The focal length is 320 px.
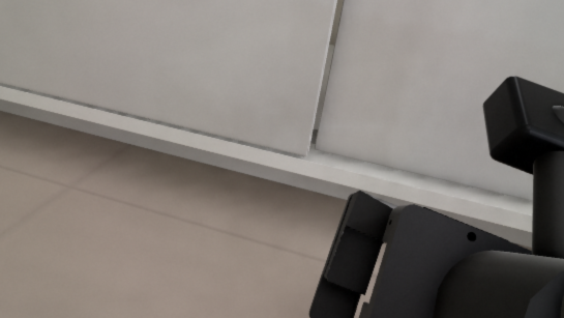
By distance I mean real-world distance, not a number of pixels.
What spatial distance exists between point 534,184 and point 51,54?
414 mm

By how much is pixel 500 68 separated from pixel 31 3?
42.7cm

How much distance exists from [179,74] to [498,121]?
0.853 ft

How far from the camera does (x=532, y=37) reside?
233 mm

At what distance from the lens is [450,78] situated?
10.27 inches

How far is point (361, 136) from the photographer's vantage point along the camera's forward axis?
1.006 ft

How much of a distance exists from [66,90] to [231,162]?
21.2 centimetres

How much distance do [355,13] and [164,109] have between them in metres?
0.206

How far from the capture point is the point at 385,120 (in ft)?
0.961

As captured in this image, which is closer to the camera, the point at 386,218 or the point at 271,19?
the point at 386,218

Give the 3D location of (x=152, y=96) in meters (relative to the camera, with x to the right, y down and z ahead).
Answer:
(-0.131, -0.064, 0.325)

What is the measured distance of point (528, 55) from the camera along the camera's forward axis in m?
0.239

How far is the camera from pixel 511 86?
14.7cm

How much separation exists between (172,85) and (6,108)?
0.402m

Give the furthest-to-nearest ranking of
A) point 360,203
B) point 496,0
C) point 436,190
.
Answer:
point 436,190, point 496,0, point 360,203

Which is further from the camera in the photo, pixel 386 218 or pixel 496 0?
pixel 496 0

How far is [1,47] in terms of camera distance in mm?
343

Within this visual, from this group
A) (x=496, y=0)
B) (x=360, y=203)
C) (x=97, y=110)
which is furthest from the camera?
(x=97, y=110)

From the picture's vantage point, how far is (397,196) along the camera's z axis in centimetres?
30.7

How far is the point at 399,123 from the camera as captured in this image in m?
0.291

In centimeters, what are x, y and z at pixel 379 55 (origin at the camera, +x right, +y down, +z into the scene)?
(8.2, -8.8, 26.6)

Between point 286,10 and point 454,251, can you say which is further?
point 286,10

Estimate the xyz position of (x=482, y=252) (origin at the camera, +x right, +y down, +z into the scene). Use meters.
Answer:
(0.083, 0.038, 0.136)
